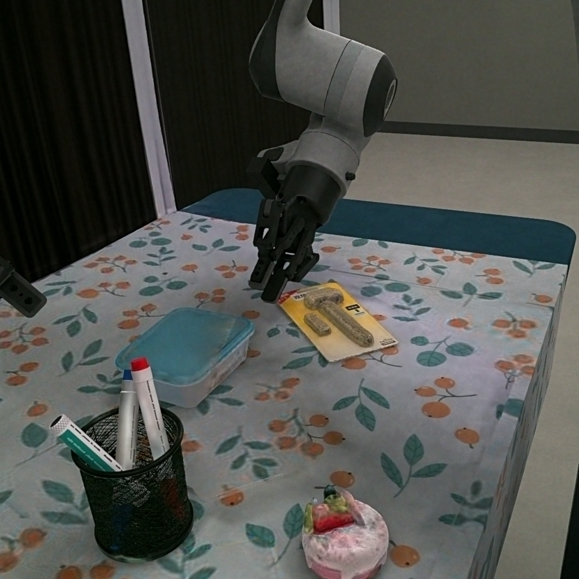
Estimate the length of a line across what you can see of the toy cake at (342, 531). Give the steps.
Real size ≈ 6.7 cm
Edges: (302, 531), (387, 531)
Size in the image = 387 - 302 = 85 px
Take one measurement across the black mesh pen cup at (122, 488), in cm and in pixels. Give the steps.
Real size ≈ 8.7 cm
Edges: (87, 499), (184, 471)
Size in the image = sqrt((184 - 87)^2 + (499 - 471)^2) = 101 px
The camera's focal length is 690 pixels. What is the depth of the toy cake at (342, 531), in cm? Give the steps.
Distance = focal length * real size / size in the image = 690 * 6.7 / 85 = 54.4 cm
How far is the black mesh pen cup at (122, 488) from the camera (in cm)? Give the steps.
Distance = focal length * real size / size in the image = 690 * 8.7 / 101 = 59.4 cm
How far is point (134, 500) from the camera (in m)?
0.535
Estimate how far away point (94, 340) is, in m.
0.896
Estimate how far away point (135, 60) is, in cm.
143.9
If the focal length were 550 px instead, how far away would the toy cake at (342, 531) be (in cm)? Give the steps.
Distance = focal length * real size / size in the image = 550 * 6.7 / 85 = 43.4 cm
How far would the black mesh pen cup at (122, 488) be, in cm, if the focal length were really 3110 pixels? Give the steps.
Distance = focal length * real size / size in the image = 3110 * 8.7 / 101 = 267.9 cm
